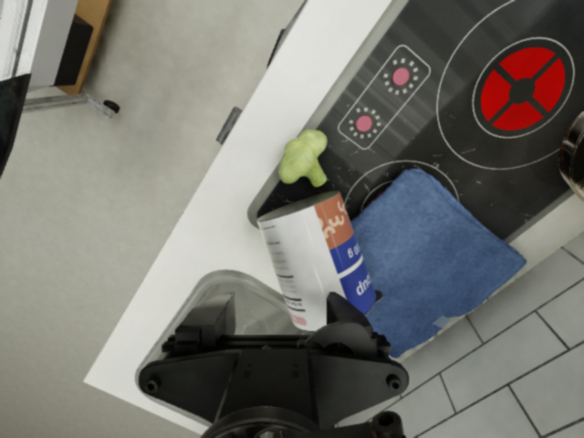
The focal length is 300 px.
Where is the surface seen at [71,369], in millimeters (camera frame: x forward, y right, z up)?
(1477, -1087, -741)

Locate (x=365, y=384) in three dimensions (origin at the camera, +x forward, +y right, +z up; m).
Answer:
(0.113, 0.028, -0.062)

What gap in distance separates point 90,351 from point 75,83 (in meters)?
1.222

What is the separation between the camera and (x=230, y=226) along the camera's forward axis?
266 millimetres

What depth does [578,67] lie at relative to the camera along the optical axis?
191mm

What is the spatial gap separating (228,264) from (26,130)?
3.519 feet

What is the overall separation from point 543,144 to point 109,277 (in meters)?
1.370

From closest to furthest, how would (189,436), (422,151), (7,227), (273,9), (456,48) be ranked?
1. (456,48)
2. (422,151)
3. (273,9)
4. (7,227)
5. (189,436)

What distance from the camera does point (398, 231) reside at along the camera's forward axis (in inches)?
9.23

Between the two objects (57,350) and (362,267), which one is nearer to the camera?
(362,267)

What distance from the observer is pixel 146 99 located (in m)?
0.879

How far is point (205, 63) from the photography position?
0.825 m

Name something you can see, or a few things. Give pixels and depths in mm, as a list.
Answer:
- green vegetable (297, 161): 202 mm

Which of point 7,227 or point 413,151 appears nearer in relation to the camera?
point 413,151

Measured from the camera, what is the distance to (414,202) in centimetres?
22.3

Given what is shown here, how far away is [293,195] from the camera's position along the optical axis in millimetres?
244

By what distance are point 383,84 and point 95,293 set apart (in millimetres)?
1414

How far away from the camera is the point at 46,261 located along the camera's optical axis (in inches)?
46.49
